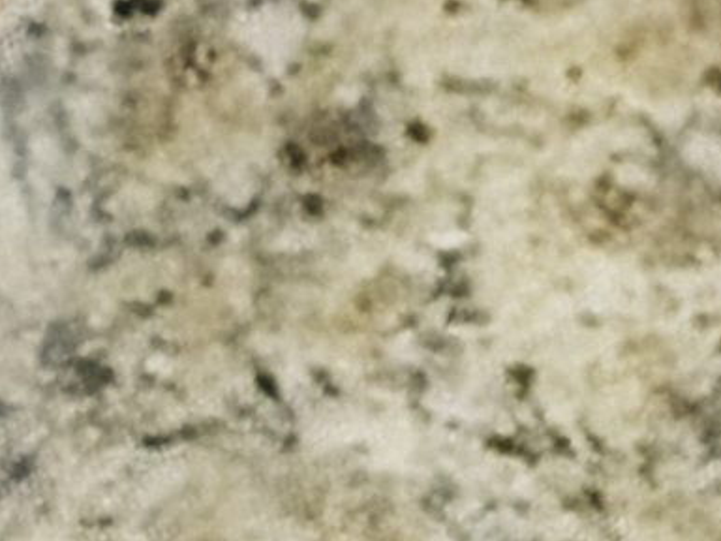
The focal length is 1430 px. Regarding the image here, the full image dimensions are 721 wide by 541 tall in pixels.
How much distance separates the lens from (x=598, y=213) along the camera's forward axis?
261 millimetres

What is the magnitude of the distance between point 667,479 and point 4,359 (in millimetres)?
126

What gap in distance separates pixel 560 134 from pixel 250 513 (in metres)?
0.093

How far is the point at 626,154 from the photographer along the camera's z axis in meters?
0.259

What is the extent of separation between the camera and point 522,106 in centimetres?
25.9

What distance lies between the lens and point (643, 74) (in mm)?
256

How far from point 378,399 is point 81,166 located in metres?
0.070

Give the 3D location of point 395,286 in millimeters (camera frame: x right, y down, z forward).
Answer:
(6, 3, 266)

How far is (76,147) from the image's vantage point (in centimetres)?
26.5

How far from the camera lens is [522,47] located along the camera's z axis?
257 millimetres

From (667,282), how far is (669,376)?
0.018 m

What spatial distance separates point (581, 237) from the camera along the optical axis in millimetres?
262

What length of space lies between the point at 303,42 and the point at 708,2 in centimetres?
7.3

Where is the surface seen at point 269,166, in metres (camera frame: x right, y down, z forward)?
(-0.017, -0.019, 0.263)

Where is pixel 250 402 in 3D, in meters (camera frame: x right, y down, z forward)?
(-0.020, 0.025, 0.272)

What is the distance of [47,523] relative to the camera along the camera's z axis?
278mm

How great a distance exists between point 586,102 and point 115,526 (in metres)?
0.120

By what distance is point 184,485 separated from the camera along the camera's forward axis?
0.904 ft
